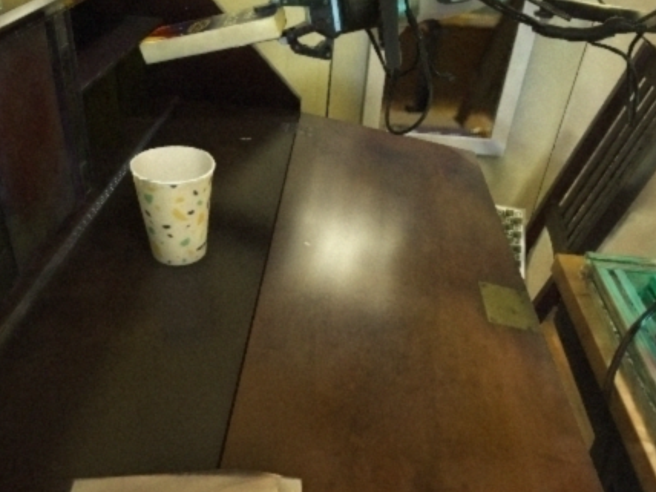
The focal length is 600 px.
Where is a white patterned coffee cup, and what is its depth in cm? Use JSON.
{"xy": [181, 226], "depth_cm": 63.4}
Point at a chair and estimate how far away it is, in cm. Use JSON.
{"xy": [655, 155], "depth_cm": 96.1}
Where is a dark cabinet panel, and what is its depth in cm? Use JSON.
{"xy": [42, 163], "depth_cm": 64.7}
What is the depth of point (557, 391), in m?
0.618
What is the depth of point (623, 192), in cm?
100.6
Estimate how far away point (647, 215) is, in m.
1.684
